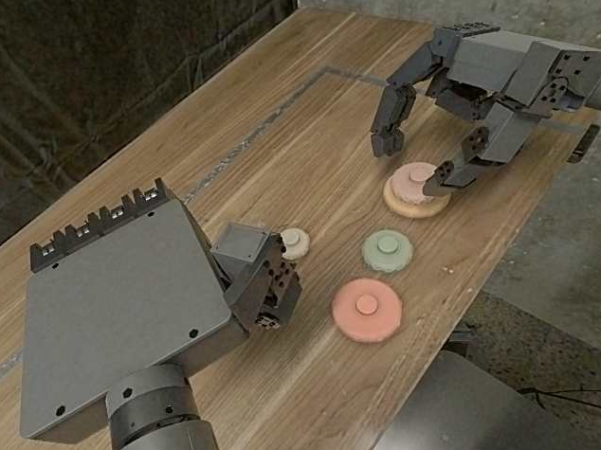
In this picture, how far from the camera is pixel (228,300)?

15.3 centimetres

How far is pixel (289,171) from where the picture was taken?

58.2 centimetres

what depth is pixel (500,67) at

33.2 centimetres

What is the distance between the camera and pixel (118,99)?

67.4 centimetres

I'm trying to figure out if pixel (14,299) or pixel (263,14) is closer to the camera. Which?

pixel (14,299)

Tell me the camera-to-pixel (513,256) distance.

107.4 centimetres

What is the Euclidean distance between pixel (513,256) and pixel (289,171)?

89.0 centimetres

